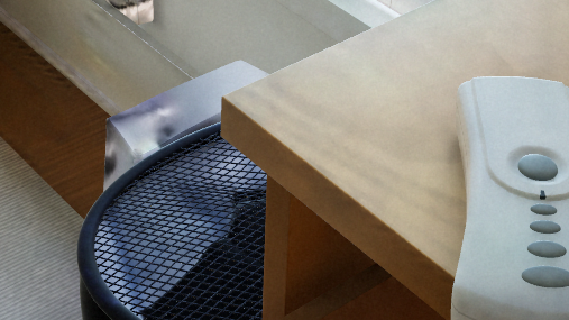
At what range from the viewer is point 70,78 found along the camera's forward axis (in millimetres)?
1813

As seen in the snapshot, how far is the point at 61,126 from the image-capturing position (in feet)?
5.702

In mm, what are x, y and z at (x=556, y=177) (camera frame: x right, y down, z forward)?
(96, 6, 437)

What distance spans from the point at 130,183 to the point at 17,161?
0.662m

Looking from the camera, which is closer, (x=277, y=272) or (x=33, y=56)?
(x=277, y=272)

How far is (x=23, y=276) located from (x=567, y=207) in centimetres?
115.9

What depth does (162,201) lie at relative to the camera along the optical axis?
3.511 ft

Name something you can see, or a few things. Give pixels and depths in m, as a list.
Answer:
- black mesh basket (103, 314): 0.907 m
- white remote control (519, 277): 0.404 m

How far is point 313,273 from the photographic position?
0.602 m

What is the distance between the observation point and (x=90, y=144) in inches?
67.28

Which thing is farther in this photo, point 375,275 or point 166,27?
point 166,27

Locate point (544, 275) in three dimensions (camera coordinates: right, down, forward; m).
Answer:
(0.085, 0.038, 0.402)

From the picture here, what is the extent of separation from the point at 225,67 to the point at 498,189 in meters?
0.781

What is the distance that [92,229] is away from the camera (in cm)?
97.7

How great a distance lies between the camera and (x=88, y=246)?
0.953 meters

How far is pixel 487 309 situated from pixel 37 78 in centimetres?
149.9

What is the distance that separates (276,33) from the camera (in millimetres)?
1376

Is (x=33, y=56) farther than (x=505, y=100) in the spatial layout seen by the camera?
Yes
